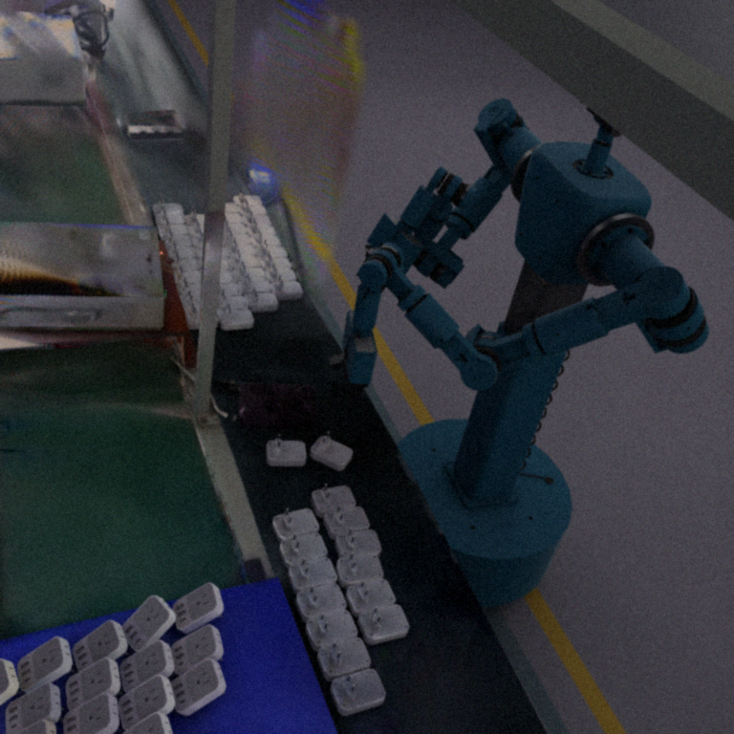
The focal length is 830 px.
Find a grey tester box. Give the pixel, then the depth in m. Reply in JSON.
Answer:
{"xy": [102, 261], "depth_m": 1.902}

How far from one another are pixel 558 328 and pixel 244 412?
707 mm

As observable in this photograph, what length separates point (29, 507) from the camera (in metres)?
1.62

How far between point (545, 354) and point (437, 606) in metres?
0.55

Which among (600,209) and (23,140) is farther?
(23,140)

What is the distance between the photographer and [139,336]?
1.86 m

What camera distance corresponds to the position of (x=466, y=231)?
2172mm

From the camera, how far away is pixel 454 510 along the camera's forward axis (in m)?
2.39

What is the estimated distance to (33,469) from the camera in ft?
5.56

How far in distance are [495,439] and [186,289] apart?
915mm

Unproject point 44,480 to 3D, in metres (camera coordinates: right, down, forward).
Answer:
(-0.650, 0.228, 1.678)

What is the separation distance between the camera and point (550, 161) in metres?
1.84

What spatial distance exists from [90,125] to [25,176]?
1.387 feet

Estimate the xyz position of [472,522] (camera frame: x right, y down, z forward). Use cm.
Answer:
(30.0, 44.2, 236.9)

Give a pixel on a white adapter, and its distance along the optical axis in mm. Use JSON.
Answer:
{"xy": [291, 449], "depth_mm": 1816}

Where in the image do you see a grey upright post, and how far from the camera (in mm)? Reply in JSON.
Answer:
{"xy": [202, 393], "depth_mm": 1835}

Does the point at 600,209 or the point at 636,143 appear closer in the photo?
the point at 636,143

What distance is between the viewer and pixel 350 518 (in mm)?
1693

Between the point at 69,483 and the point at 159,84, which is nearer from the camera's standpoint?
the point at 69,483

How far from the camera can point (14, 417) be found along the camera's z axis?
179.7 cm
